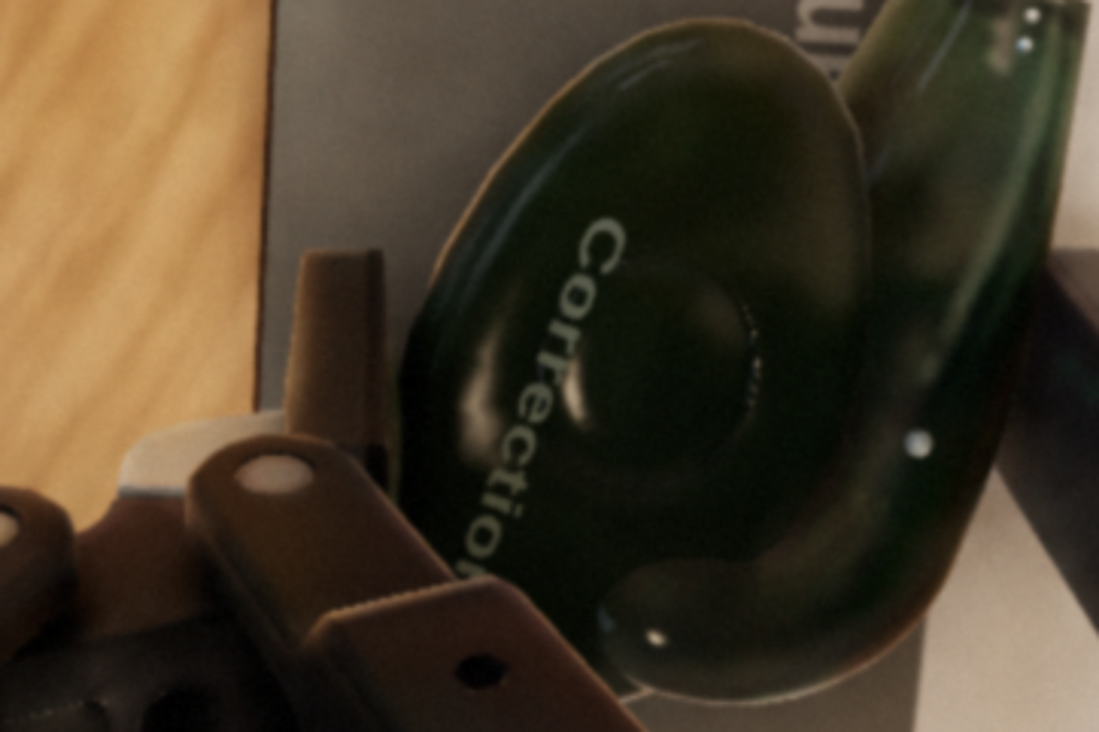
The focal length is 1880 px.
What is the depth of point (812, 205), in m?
0.152
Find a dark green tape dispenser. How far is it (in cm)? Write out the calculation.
Position in the image: (824, 302)
Opposite edges: (522, 133), (1032, 319)
Size in the image = sqrt((1032 - 522)^2 + (319 - 133)^2) = 543 px
Physical size: about 4.6 cm
Depth = focal length * physical size / size in the image = 1880 * 4.6 / 543 = 15.9 cm
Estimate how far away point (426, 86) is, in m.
0.185
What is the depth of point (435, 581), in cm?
10.8
